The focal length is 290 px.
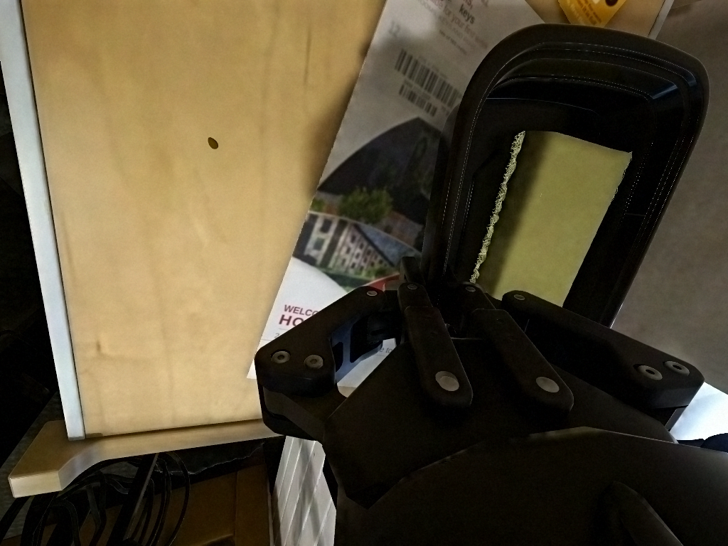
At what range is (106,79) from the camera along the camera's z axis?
0.126 m

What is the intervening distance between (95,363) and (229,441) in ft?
0.356

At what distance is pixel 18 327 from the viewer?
0.445m

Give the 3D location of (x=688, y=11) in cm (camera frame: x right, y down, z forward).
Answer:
(30.3, -24.5, 27.5)

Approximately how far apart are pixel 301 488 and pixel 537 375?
910mm

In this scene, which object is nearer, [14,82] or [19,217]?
[14,82]

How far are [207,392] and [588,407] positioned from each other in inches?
8.61

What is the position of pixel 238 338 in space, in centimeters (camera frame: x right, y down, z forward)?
(-8.4, 4.4, 19.8)

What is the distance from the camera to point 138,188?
0.146 m

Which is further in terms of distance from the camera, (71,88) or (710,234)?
(710,234)

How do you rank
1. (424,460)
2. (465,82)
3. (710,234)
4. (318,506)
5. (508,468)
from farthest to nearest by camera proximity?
(318,506)
(710,234)
(465,82)
(424,460)
(508,468)

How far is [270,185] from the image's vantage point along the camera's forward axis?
165 mm

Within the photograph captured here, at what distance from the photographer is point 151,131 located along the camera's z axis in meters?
0.138

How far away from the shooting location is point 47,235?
141mm

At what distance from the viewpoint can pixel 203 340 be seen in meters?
0.190

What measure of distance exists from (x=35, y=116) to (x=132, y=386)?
0.151 metres

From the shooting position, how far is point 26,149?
126mm

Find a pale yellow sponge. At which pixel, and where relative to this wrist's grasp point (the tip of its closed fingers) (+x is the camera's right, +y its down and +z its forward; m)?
[548, 259], offset (0.077, -0.008, 0.004)
